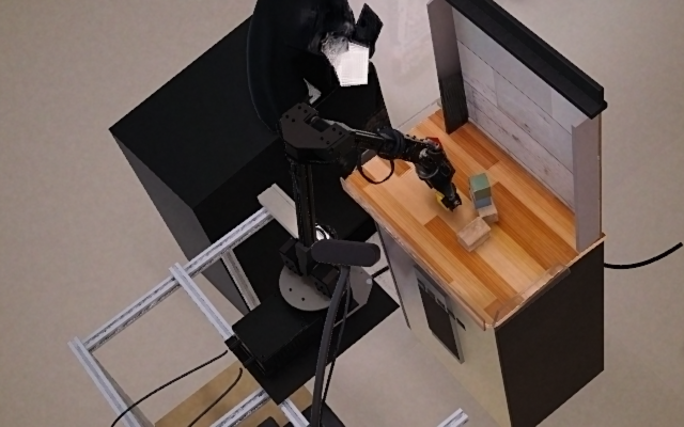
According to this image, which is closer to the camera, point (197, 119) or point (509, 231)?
point (509, 231)

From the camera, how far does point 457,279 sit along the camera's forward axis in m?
1.93

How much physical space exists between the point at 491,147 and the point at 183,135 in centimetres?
59.4

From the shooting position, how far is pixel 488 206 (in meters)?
1.96

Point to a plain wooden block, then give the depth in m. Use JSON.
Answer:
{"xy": [469, 235], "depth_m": 1.937}

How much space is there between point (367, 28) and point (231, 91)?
0.955ft

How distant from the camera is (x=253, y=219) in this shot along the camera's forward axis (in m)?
2.06

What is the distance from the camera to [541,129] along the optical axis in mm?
1853

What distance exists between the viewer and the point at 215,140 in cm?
221.1

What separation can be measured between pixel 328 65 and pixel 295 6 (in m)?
0.16

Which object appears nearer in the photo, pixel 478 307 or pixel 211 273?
pixel 478 307

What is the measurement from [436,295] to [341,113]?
44.4 centimetres

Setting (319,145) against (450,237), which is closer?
(319,145)

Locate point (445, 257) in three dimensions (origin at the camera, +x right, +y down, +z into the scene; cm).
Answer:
(17.3, 7.4, 195.7)

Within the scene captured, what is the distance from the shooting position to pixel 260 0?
236.7 cm

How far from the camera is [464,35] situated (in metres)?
1.87

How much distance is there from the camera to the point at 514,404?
2174 millimetres

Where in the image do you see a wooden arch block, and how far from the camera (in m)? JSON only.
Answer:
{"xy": [490, 212], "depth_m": 1.952}

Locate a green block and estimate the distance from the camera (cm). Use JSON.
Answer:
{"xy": [478, 186], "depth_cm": 191.4}

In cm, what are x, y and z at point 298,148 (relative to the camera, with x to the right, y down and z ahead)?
(-5.9, -8.9, 159.9)

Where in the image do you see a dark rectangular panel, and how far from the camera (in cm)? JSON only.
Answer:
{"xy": [447, 323], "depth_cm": 211.7}
